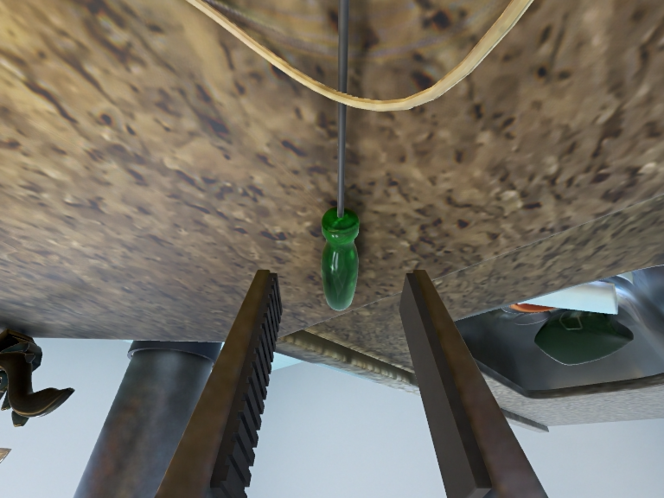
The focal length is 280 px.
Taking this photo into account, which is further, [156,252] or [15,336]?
[15,336]

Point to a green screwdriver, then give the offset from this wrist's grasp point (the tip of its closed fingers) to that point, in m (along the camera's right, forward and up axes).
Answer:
[337,274], offset (0.000, 0.051, 0.001)

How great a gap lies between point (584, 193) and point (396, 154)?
0.103 m

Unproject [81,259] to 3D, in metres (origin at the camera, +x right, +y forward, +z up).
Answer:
(-0.168, 0.189, -0.007)

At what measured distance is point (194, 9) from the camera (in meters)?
0.086

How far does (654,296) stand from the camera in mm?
413

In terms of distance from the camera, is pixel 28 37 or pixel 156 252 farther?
pixel 156 252

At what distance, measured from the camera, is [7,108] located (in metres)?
0.109

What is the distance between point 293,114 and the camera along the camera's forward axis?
112 millimetres

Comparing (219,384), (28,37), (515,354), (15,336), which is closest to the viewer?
(219,384)

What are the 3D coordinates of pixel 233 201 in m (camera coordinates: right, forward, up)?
(-0.052, 0.148, 0.025)

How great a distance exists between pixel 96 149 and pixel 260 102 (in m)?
0.078

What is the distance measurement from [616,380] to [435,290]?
0.862 m

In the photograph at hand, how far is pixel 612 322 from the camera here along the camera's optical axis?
0.541 metres

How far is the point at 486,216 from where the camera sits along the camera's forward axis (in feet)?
0.518

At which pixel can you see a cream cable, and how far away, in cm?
(434, 93), 6.1 cm

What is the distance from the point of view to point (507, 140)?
0.121 metres

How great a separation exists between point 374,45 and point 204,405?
0.116 metres

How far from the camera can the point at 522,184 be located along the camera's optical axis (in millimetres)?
140

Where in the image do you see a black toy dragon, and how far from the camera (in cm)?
(15, 365), 22.0 cm
